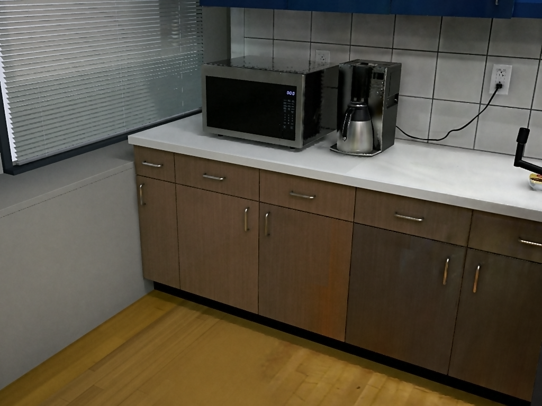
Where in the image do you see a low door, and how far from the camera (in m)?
[289, 289], 2.534 m

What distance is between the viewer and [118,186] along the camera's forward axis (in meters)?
2.695

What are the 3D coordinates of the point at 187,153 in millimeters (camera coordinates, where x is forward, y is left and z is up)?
(2541, 366, 218)

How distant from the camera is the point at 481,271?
2.083m

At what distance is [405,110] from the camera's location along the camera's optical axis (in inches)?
104.11

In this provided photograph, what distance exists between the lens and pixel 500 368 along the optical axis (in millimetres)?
2163

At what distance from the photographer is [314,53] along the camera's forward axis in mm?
2777

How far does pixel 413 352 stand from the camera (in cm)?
232.7

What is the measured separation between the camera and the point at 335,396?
2318 millimetres

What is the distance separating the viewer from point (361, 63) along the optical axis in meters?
2.414

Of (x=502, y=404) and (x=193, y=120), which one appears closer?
(x=502, y=404)

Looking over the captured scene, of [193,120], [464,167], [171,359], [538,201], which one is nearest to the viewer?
[538,201]

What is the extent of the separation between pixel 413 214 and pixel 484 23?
880mm

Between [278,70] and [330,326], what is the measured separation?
110.6 cm

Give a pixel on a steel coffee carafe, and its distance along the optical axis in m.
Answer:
(359,126), 2.390 m

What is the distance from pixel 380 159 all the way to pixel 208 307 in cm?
116.4

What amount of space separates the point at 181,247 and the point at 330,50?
45.80 inches

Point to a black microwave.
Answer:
(283, 88)

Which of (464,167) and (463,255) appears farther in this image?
(464,167)

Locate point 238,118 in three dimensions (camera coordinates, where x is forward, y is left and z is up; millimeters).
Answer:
(2549, 140, 369)
